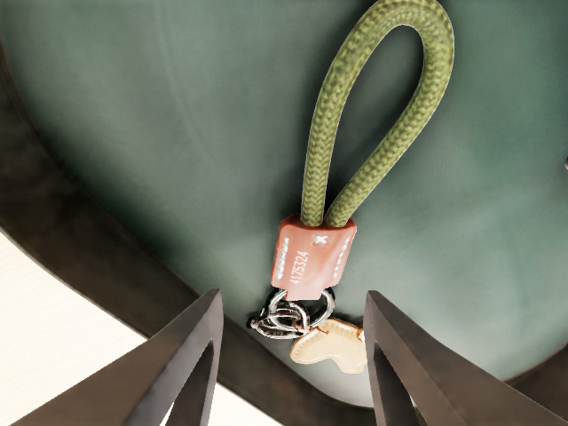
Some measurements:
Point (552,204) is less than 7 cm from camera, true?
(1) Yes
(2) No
(2)
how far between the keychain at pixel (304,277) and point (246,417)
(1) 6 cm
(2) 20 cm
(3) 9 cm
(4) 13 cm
(4)
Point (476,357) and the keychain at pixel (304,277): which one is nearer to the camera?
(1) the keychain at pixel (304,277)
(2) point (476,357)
(1)
